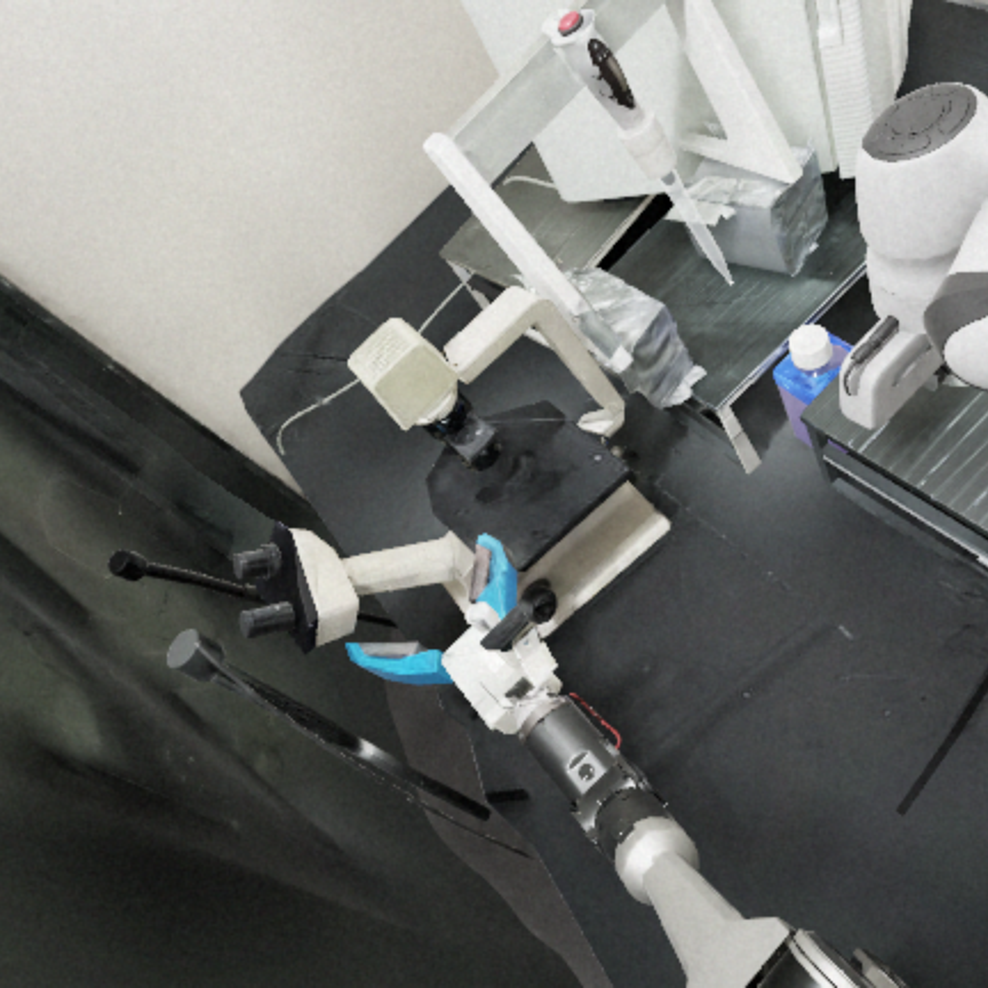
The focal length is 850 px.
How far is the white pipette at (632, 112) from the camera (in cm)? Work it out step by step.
Physical size ≈ 16.8 cm
Opposite edges: (559, 9), (672, 169)
Apparent size = √((672 − 559)² + (169 − 9)²) = 196 px
Depth = focal length × physical size ÷ apparent size = 850 × 16.8 ÷ 196 = 72.9 cm
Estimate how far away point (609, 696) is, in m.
0.99
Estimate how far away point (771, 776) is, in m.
0.87
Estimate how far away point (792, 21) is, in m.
0.81
